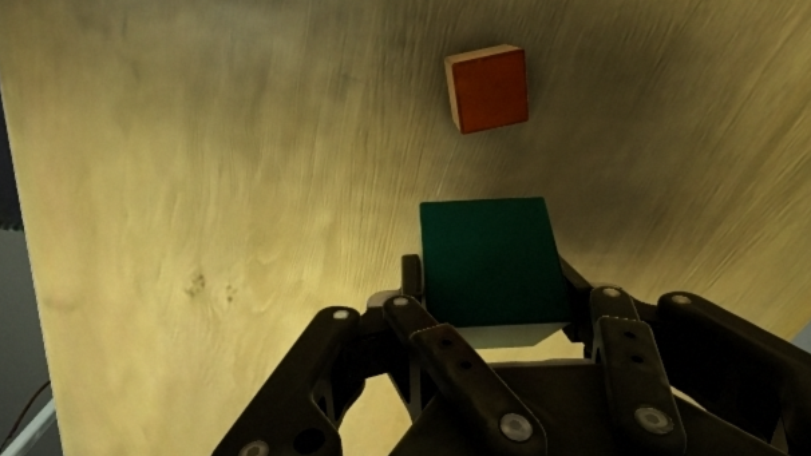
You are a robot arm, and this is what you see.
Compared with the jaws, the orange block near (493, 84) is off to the right.
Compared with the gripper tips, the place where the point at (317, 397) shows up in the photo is lower.
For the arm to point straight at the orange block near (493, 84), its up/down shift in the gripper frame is 78 mm up.
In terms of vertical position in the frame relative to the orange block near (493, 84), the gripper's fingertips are further down.
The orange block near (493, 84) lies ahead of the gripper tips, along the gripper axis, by 64 mm.
